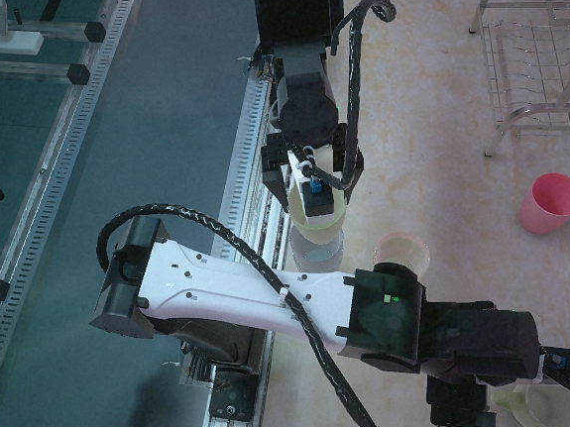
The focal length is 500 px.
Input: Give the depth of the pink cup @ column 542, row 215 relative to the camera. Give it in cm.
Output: 80.6
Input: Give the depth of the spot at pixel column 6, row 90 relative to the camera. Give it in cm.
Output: 214.8
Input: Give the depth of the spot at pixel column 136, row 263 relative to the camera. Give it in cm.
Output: 44.4
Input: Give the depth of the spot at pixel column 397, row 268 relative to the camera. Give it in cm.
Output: 45.2
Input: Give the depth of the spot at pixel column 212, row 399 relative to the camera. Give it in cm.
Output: 80.4
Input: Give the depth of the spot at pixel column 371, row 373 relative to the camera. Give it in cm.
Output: 80.9
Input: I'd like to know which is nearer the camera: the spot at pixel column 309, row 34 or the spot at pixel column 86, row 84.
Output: spot at pixel column 309, row 34
